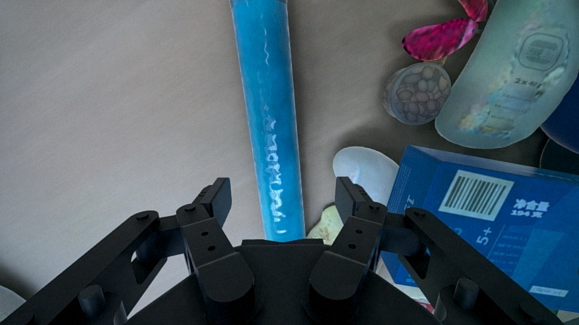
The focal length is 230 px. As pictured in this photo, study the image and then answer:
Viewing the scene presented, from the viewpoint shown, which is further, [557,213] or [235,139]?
[235,139]

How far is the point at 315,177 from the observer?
262mm

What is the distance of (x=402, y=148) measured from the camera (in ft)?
0.832

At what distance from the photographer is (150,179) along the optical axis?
0.258 meters

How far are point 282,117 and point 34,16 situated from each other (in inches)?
9.45

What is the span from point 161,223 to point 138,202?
201 mm

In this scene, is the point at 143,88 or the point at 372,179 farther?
the point at 143,88

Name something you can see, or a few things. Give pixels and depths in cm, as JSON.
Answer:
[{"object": "blue tube", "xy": [266, 55], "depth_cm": 17.9}]

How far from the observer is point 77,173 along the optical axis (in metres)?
0.254

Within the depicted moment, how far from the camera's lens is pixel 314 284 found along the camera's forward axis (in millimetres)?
57

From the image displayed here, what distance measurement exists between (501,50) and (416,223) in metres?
0.178

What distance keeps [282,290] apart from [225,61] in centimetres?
21.4

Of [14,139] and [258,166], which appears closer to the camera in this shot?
[258,166]

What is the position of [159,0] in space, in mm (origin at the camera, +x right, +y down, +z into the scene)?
(-115, -144, 204)

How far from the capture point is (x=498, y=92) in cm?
18.3

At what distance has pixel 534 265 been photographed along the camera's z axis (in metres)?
0.171

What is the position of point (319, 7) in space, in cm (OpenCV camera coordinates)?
(2.7, -14.1, 20.9)

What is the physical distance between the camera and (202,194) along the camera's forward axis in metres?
0.131
